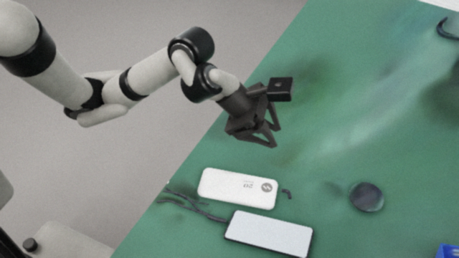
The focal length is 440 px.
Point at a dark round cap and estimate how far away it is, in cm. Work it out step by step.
Location: (363, 197)
Edges: (349, 197), (383, 197)
Apparent size = 383 - 349 = 34 px
Actual size: about 7.1 cm
Depth = focal length * actual size / apparent size = 440 * 7.1 / 34 = 91.9 cm
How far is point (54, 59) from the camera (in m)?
0.722
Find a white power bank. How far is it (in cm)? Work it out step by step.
Location: (220, 180)
Edges: (200, 181), (275, 195)
Apparent size = sqrt((275 - 200)^2 + (195 - 181)^2) = 76 px
Actual size: about 16.1 cm
Depth = focal length * actual size / apparent size = 440 * 16.1 / 76 = 93.2 cm
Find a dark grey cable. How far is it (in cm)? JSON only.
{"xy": [213, 218], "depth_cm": 87.0}
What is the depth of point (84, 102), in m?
0.845
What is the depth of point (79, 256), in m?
1.413
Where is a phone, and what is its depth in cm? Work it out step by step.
Location: (295, 236)
Edges: (228, 224), (311, 244)
Apparent size = sqrt((311 - 228)^2 + (244 - 224)^2) = 85 px
Actual size: about 16.5 cm
Depth = focal length * actual size / apparent size = 440 * 16.5 / 85 = 85.4 cm
